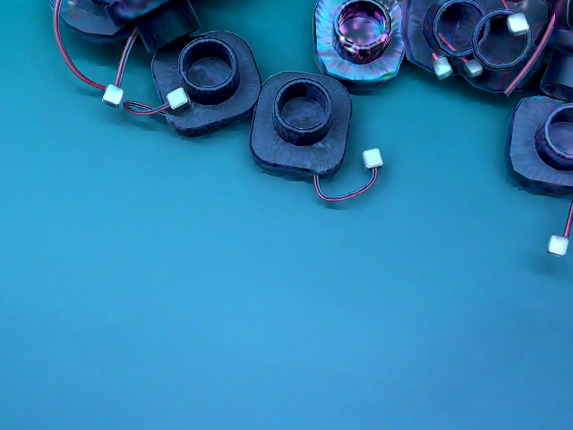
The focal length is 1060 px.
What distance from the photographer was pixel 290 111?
0.854ft

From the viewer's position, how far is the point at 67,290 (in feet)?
0.835

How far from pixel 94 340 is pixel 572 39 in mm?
134

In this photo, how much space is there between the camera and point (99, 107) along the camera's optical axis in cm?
26.7

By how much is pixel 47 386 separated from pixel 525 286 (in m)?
0.117

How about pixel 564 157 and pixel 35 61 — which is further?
pixel 35 61

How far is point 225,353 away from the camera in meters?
0.251

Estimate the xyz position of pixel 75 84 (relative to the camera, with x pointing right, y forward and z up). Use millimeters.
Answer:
(-53, 268, 33)

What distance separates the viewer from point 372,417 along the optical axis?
0.813 feet

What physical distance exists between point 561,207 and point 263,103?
78 millimetres

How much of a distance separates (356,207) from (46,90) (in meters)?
0.084

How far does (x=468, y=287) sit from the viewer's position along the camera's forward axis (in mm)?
256

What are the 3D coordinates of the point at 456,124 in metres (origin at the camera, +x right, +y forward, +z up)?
(0.043, 0.267, 0.023)

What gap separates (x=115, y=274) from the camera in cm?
25.6

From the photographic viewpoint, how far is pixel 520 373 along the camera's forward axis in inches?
9.88

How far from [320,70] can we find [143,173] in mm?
52

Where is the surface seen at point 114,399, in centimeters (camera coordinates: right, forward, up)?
(-4.0, 24.8, -4.3)

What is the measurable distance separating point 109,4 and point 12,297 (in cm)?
7.4

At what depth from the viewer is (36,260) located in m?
0.256

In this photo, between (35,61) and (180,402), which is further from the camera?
(35,61)
